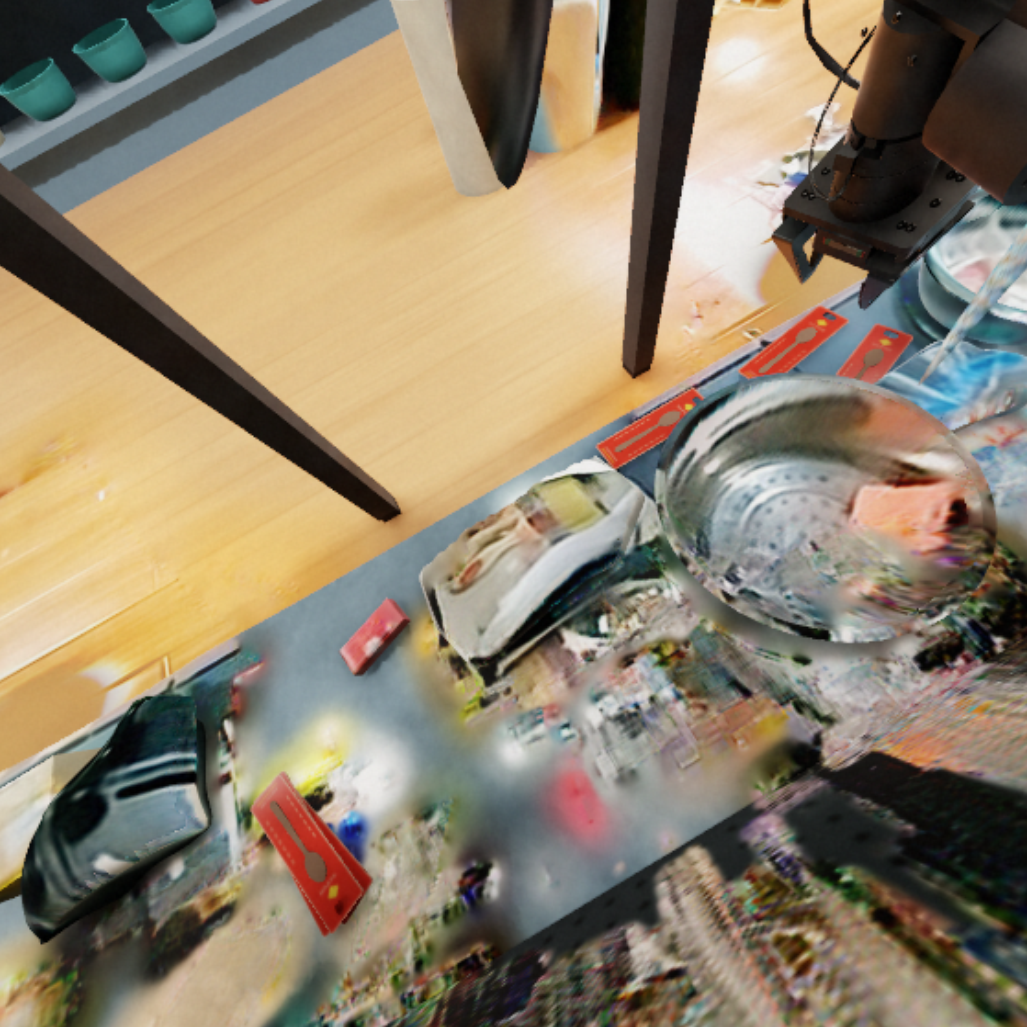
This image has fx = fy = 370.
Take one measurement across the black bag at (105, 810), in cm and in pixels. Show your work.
True size ~ 12.5 cm
Edges: (68, 780), (164, 859)
Size in pixels = sqrt((164 - 68)**2 + (859 - 780)**2) = 124 px
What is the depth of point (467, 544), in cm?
40.6
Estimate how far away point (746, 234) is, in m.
0.791
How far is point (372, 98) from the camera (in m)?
1.343
